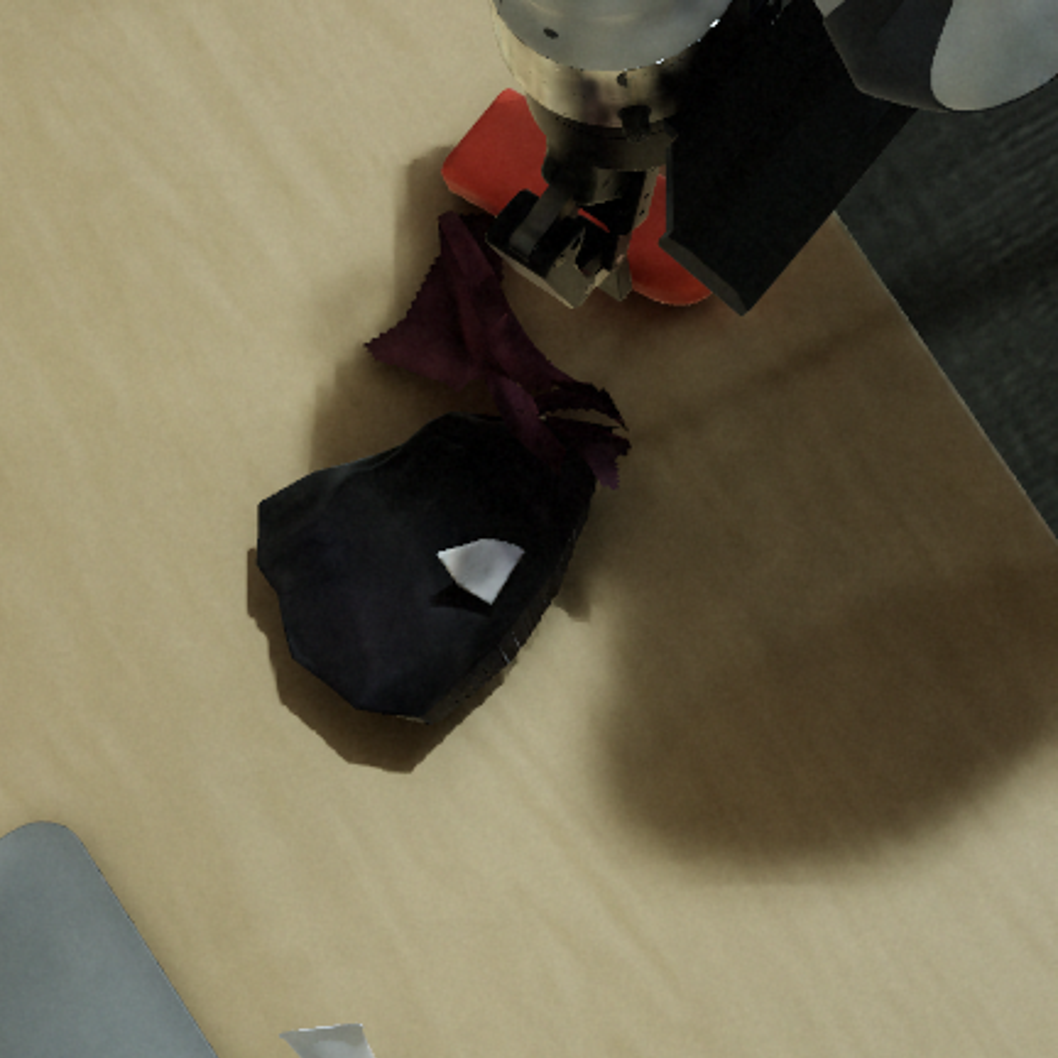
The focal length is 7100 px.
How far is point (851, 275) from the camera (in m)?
2.57
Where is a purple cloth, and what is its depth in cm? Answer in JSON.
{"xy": [471, 312], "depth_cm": 260.4}
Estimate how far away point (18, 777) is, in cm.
258.4
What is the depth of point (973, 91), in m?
2.29
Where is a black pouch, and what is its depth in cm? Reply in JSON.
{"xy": [473, 559], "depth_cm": 251.0}
